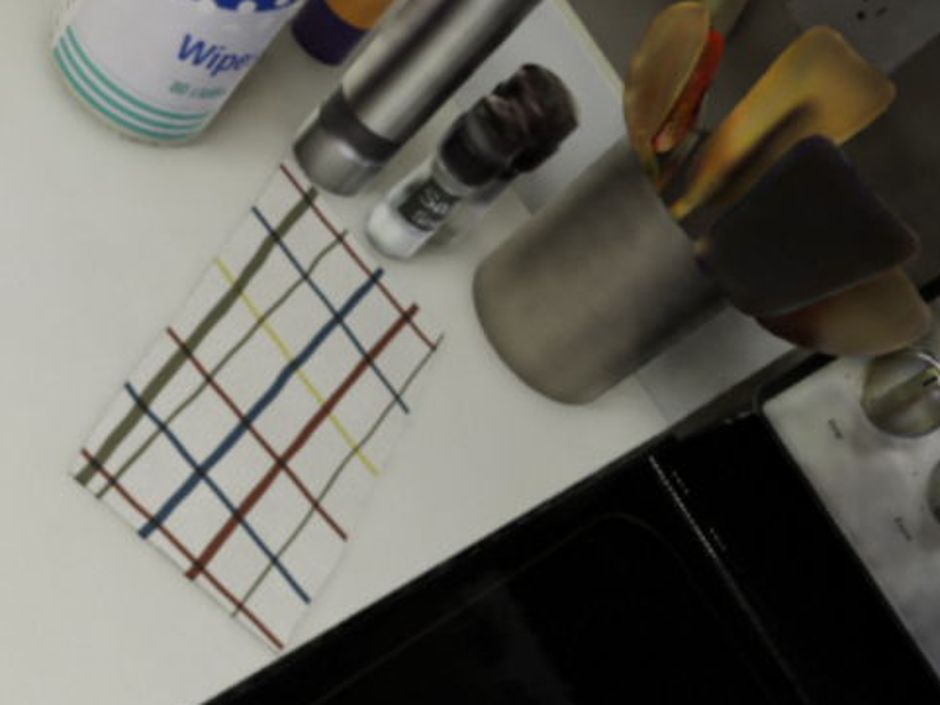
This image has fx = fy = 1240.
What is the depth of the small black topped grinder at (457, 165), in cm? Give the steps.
Actual size ≈ 12.5 cm
Opposite edges: (376, 248), (514, 109)
Apparent size = √((514 - 376)² + (248 - 109)²) = 196 px
Depth = focal length × actual size / apparent size = 1240 × 12.5 / 196 = 79.1 cm
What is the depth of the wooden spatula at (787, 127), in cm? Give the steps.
Actual size ≈ 11.2 cm
Opposite edges: (708, 207), (859, 55)
Apparent size = √((859 - 708)² + (207 - 55)²) = 214 px
Depth = focal length × actual size / apparent size = 1240 × 11.2 / 214 = 64.9 cm
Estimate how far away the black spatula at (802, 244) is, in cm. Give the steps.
Actual size ≈ 7.4 cm
Opposite edges: (752, 187), (843, 291)
Apparent size = √((843 - 752)² + (291 - 187)²) = 138 px
Depth = focal length × actual size / apparent size = 1240 × 7.4 / 138 = 66.5 cm
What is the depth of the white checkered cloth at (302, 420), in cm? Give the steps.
Actual size ≈ 14.3 cm
Opposite edges: (168, 325), (377, 473)
Apparent size = √((377 - 168)² + (473 - 325)²) = 256 px
Depth = focal length × actual size / apparent size = 1240 × 14.3 / 256 = 69.3 cm
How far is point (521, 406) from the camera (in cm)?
81.7
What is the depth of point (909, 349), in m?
0.69
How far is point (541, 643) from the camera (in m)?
0.72
